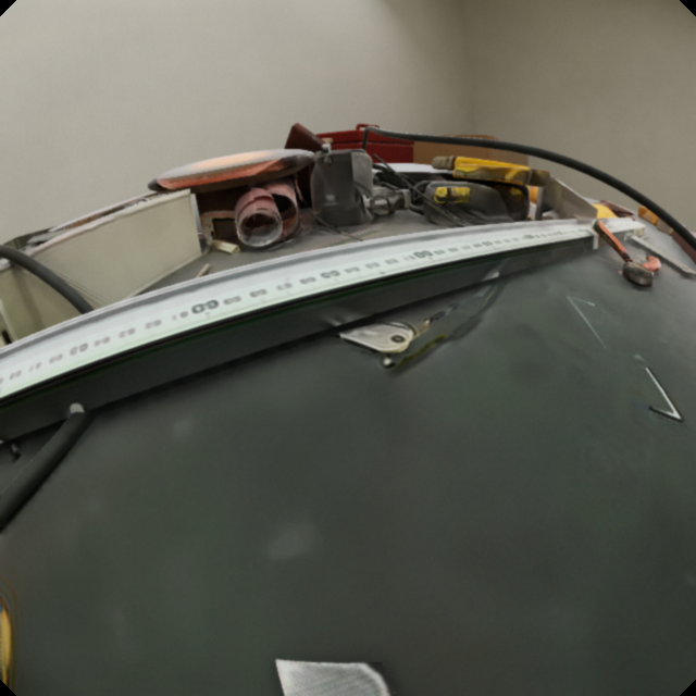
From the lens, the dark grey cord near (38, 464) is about 7 centimetres away.
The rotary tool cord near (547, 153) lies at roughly 14 centimetres from the camera.
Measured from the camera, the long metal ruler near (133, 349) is 9 centimetres away.
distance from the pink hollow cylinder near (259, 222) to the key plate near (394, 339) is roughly 22 centimetres
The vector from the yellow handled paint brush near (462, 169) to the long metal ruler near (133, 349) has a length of 33 centimetres.
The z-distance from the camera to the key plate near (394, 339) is 12 centimetres.
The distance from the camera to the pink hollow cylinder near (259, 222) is 28 centimetres.
